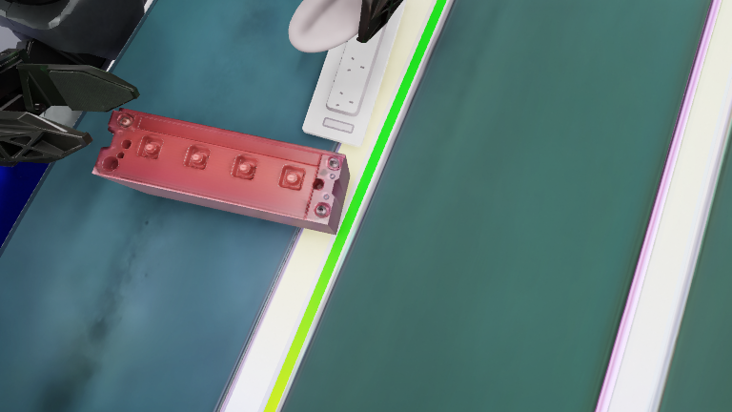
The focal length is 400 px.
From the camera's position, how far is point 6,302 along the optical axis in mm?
339

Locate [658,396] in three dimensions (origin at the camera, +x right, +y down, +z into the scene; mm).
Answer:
(233, 152, 318)

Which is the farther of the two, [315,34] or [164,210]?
[164,210]

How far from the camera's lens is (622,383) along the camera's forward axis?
31.8cm

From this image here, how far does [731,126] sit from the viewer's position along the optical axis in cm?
35.8

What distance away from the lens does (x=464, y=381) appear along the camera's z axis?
1.058ft

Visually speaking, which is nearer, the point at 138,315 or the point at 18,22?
the point at 138,315

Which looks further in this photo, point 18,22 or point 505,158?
point 18,22

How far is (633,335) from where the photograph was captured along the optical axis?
0.33 m

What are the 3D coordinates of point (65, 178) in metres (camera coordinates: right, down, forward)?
(-0.271, -0.024, 0.358)

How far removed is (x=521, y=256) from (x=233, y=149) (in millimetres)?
249

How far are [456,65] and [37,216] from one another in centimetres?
40.2

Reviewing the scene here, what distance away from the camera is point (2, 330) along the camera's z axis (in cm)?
33.5

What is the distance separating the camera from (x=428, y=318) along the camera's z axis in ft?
1.09

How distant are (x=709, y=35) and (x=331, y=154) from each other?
379mm

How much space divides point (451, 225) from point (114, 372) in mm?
305

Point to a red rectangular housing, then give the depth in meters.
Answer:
[215,175], 0.286 meters

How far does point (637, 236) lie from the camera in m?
0.34
